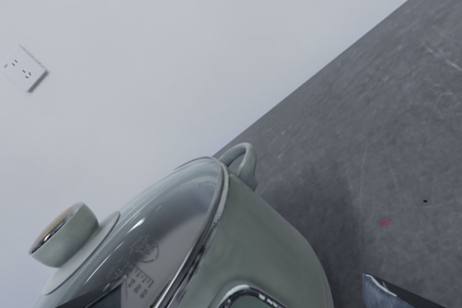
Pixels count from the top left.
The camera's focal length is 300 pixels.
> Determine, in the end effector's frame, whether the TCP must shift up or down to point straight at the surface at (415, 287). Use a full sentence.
To aim directly at the surface at (415, 287), the end effector must shift, in its own frame, down.
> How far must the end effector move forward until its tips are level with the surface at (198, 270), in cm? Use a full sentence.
Along the tool axis, the surface at (198, 270) sits beyond the tool tip by 3.1 centimeters.
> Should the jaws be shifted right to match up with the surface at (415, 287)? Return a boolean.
True
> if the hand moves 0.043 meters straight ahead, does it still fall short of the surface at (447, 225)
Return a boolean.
True
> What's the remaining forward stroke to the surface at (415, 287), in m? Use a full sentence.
Along where the gripper points, the separation between its tips and the surface at (415, 287) is 0.086 meters.
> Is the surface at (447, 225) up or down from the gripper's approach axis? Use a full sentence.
In the gripper frame, the vertical direction toward the surface at (447, 225) is down.
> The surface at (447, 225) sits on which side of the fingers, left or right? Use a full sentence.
To line up with the surface at (447, 225), the gripper must shift right.
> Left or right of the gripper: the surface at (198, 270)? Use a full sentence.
Horizontally, the surface at (198, 270) is offset from the gripper to the left.
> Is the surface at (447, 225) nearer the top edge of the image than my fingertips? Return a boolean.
True.
